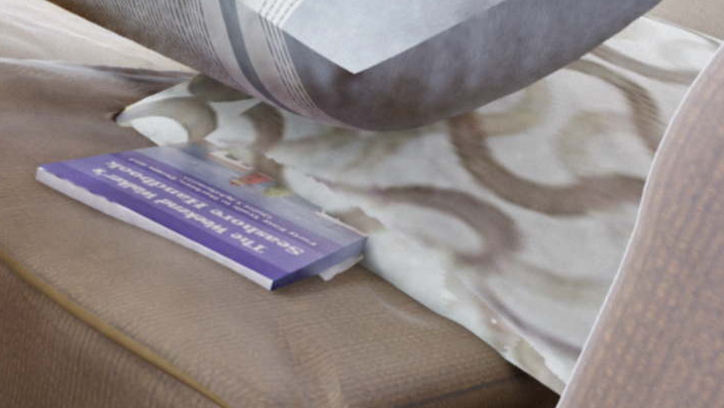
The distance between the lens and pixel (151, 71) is 0.838 m.
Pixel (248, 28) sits 0.447 m from the camera.
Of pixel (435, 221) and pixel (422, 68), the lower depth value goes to pixel (422, 68).
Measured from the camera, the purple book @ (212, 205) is 0.491 m away.
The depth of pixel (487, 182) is 0.524 m.
